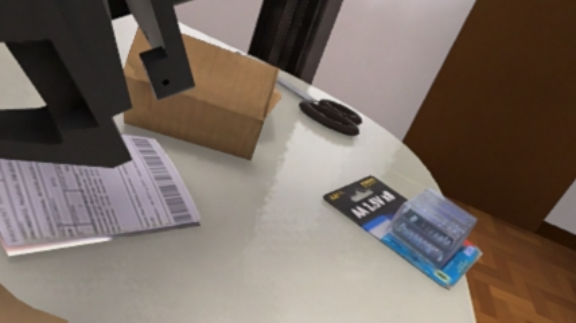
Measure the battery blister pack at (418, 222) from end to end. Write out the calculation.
Physical size ≈ 12.5 cm
Endpoints: (359, 179), (473, 263)
Size in pixels = √((473 − 359)² + (263 − 179)²) = 142 px
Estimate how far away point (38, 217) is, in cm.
23.7
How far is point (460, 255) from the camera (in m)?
0.395
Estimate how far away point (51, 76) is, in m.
0.121
